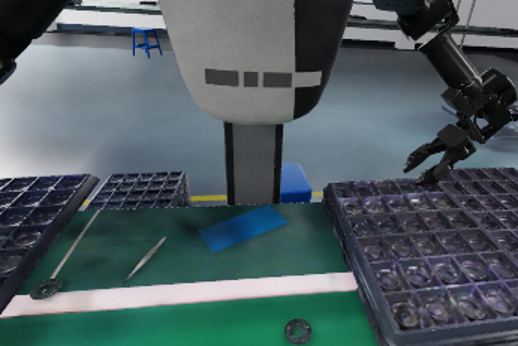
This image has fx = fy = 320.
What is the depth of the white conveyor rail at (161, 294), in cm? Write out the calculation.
Physical size ≈ 60.3 cm
Opposite edges: (6, 307), (354, 279)
Size in pixels = sqrt((354 - 6)^2 + (307 - 279)^2) = 349 px
Distance from the camera = focal length * physical size / size in pixels = 320 * 60.3 / 349 = 55.3 cm
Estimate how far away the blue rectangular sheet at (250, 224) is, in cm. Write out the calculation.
Physical size ≈ 18.6 cm
Opposite edges: (205, 241), (279, 214)
Size in pixels = sqrt((279 - 205)^2 + (241 - 214)^2) = 79 px
Distance from the camera = focal length * physical size / size in pixels = 320 * 18.6 / 79 = 75.3 cm
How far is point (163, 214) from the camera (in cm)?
76.8
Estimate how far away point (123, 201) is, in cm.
119.5
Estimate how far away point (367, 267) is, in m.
0.590
